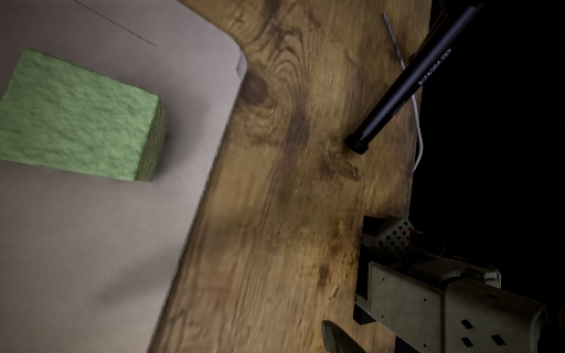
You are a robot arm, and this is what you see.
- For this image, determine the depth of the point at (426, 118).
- 1.007 m
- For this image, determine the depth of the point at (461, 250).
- 0.839 m
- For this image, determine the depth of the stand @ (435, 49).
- 0.122 m
